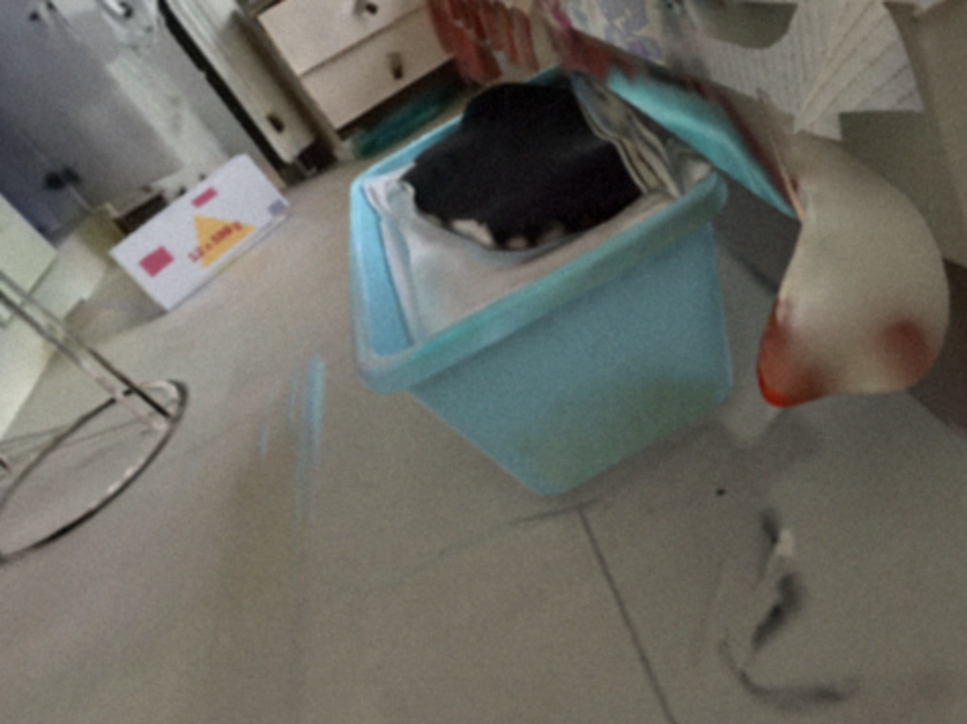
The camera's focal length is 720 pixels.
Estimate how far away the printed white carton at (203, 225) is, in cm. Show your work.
Physical size ~ 36.1 cm
Opposite edges: (137, 282), (263, 175)
Size in pixels = sqrt((263 - 137)**2 + (282 - 175)**2) = 165 px
Distance = focal length * physical size / size in pixels = 720 * 36.1 / 165 = 157.5 cm
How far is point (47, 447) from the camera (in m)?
1.279
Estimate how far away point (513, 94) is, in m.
0.887
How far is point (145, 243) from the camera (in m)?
1.558
